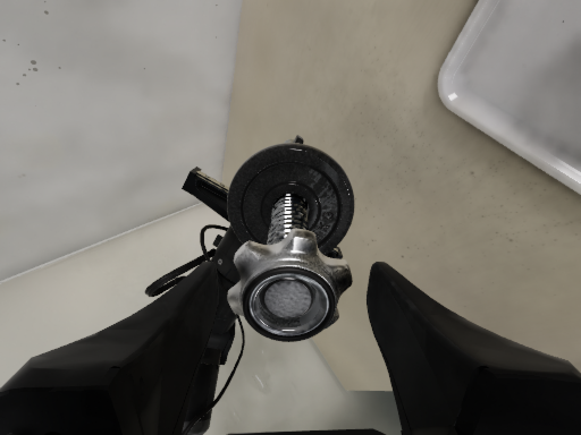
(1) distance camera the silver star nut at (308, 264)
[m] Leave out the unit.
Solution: 0.111
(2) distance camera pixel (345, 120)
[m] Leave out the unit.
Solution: 0.417
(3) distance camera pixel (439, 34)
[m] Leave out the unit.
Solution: 0.280
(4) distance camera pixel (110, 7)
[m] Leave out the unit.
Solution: 0.395
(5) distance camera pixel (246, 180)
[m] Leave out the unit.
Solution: 0.198
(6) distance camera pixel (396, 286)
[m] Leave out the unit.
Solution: 0.098
